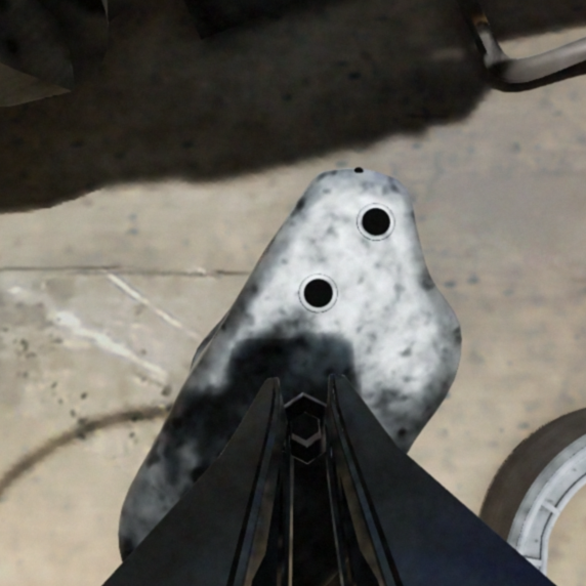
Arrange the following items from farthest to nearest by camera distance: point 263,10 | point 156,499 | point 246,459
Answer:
point 263,10, point 156,499, point 246,459

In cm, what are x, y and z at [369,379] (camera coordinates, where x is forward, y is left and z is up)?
(12.9, -2.6, -3.0)

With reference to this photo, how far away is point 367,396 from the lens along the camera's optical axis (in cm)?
12.8

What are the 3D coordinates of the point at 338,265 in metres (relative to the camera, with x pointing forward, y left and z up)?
(0.134, -0.016, 0.010)

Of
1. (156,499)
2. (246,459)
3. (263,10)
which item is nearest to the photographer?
(246,459)

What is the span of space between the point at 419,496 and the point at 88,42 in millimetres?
181

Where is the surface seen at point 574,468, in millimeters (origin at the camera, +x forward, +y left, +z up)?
(157, -119, -74)

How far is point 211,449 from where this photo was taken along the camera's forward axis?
0.423ft

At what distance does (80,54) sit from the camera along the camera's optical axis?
150 mm

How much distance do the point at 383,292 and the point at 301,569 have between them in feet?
0.32

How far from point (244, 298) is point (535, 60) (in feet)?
0.59

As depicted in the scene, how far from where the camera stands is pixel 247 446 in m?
0.07

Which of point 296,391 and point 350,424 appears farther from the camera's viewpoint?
point 296,391

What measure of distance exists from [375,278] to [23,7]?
5.52 inches

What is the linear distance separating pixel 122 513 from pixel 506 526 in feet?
0.49

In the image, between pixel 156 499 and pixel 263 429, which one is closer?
pixel 263 429

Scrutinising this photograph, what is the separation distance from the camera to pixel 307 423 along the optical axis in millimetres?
128

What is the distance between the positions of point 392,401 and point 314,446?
0.146 ft

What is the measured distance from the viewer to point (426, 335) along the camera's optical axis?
0.13m

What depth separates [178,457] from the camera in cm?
12.7

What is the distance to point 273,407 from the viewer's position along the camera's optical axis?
0.08m

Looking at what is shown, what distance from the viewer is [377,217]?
13.5cm

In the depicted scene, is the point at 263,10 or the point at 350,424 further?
the point at 263,10
